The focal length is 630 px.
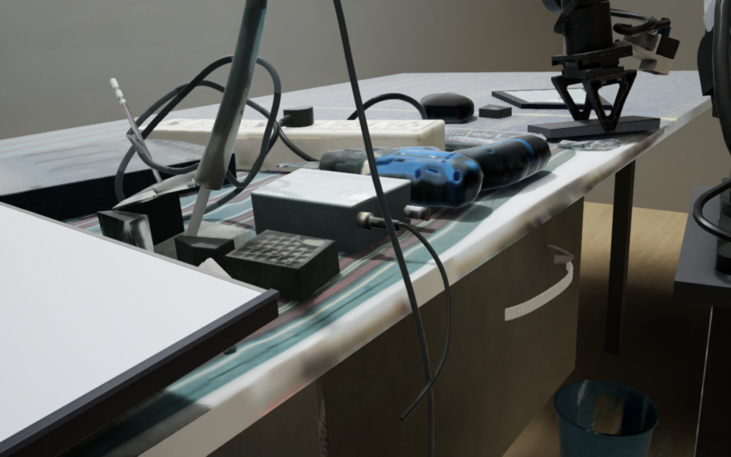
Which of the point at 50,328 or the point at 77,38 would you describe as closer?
the point at 50,328

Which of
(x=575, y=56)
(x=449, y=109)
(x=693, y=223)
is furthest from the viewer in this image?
(x=449, y=109)

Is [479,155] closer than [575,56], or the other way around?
[479,155]

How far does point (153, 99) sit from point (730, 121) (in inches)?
50.24

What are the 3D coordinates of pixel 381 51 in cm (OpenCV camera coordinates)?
(5.2, -56.8, 203.6)

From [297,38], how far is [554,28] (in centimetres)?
106.3

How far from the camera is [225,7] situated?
4.986 ft

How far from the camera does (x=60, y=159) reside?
0.704 m

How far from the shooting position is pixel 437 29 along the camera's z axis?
228.2cm

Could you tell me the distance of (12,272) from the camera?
276 mm

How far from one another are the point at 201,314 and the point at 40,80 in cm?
115.5

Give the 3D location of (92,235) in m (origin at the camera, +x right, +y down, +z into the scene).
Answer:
(-0.135, 0.004, 0.314)

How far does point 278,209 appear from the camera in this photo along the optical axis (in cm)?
48.5

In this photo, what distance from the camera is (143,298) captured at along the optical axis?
250 millimetres

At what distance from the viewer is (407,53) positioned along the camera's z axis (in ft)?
7.058

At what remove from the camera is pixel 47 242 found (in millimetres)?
307

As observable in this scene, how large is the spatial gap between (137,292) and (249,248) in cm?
15.9
